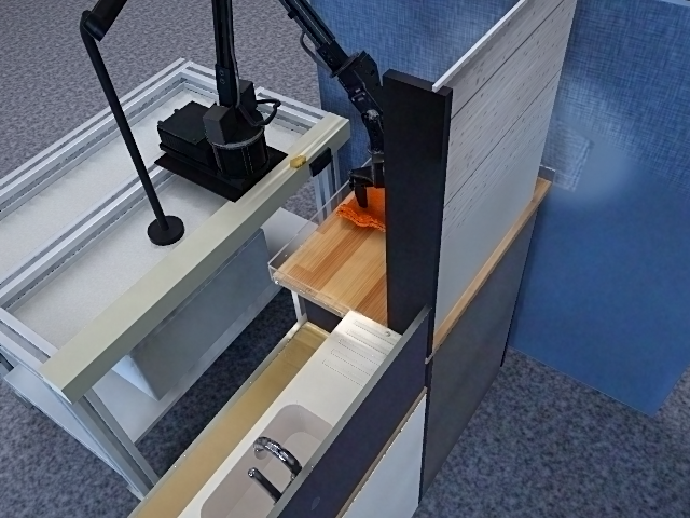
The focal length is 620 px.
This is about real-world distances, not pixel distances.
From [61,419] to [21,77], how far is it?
166.7 centimetres

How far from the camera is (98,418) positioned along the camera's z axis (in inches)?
37.50

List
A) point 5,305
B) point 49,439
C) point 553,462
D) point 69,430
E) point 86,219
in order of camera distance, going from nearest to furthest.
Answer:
point 5,305 < point 86,219 < point 69,430 < point 553,462 < point 49,439

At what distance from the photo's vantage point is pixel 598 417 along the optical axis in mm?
1284

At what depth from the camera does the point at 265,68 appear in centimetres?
224.1

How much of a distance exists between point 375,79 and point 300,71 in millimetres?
1468

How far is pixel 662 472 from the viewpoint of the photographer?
1202 millimetres

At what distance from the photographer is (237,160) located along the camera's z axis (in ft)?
3.24

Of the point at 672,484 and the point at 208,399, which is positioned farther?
the point at 208,399

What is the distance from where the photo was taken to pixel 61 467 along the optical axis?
128.6 centimetres

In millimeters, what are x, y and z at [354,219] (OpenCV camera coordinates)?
(14, -60, 936)

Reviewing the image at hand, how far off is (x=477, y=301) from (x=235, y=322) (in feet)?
1.85

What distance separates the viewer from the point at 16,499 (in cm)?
124.8

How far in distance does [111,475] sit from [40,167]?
63.3 centimetres

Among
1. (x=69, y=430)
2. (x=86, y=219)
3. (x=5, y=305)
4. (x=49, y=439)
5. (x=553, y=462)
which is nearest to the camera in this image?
(x=5, y=305)

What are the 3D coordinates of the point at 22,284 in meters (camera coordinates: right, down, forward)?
(-0.485, 0.038, 0.926)

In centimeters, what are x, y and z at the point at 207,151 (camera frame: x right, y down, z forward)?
(-22.4, -17.5, 100.7)

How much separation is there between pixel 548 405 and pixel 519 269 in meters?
0.41

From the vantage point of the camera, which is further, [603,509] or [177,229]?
[603,509]

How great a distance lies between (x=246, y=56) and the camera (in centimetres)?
230.3

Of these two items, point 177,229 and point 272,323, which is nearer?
point 177,229

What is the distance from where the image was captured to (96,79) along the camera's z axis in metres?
2.27

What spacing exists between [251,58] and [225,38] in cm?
151.3
